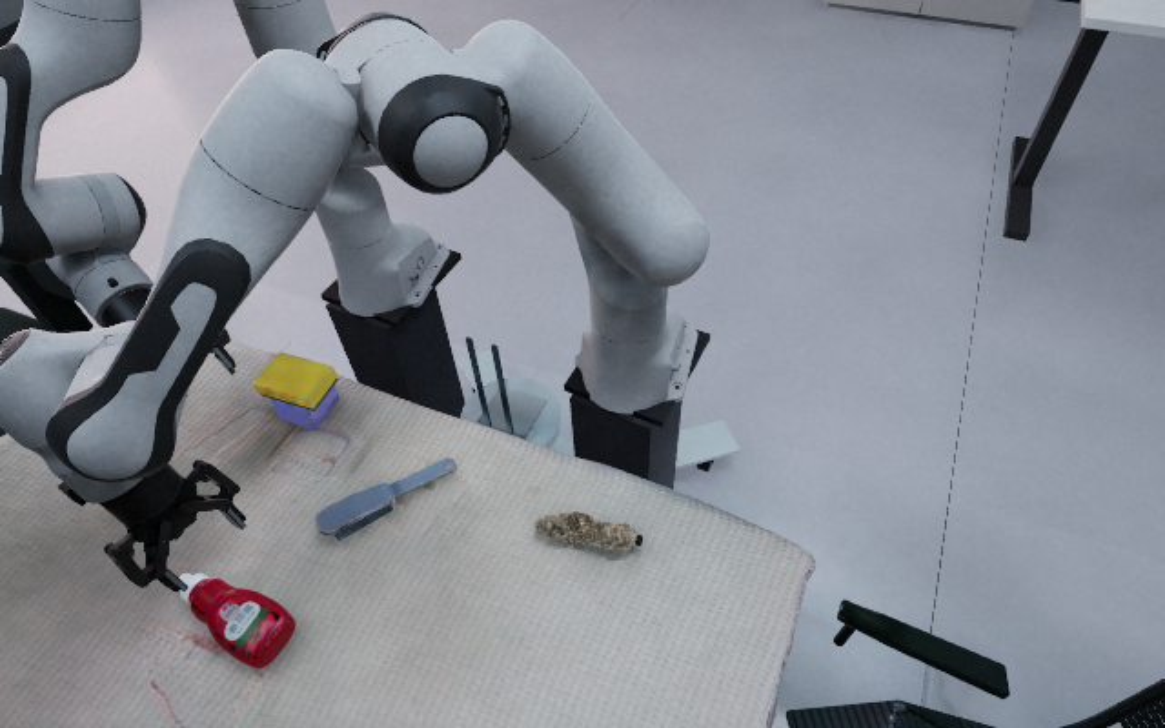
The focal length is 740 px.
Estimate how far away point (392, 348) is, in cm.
132.4
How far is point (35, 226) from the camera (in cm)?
87.1
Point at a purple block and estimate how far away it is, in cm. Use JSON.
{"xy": [290, 410], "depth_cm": 112.4}
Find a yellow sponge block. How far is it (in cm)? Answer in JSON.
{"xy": [308, 388], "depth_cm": 108.5}
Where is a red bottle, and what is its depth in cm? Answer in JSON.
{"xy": [261, 625], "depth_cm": 88.8}
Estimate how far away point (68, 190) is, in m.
0.908
